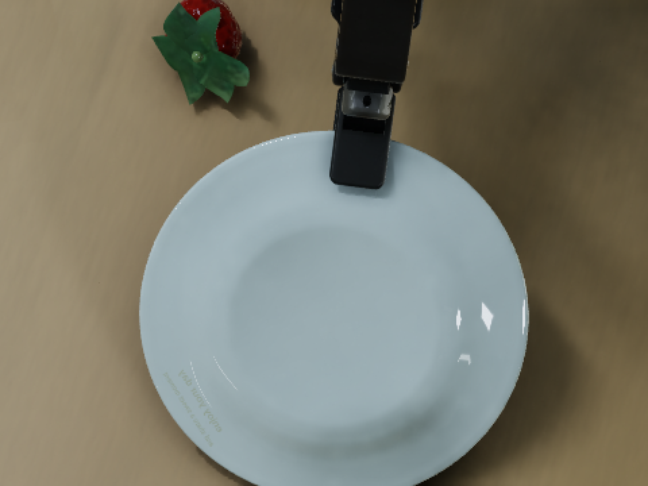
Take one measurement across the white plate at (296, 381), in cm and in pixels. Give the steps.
True size ~ 15.6 cm
Edge pixels: (139, 308), (527, 308)
Apparent size = 527 - 139 = 388 px
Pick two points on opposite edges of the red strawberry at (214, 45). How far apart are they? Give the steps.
True size ~ 3.3 cm
Edge pixels: (174, 68), (241, 31)
Apparent size = sqrt((241 - 174)**2 + (68 - 31)**2) = 77 px
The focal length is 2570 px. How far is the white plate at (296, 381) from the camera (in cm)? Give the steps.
Distance from the camera = focal length * true size / apparent size = 2570 * 15.6 / 388 = 103.3 cm
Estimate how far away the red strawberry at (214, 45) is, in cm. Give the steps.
Distance from the camera = focal length * true size / apparent size = 2570 * 3.3 / 77 = 110.1 cm
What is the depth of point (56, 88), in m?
1.116
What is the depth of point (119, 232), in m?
1.094
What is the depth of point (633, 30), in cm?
112.1
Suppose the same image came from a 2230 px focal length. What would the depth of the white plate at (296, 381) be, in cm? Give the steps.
Distance from the camera = focal length * true size / apparent size = 2230 * 15.6 / 388 = 89.7 cm
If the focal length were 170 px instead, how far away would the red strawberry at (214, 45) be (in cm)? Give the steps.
Distance from the camera = focal length * true size / apparent size = 170 * 3.3 / 77 = 7.3 cm
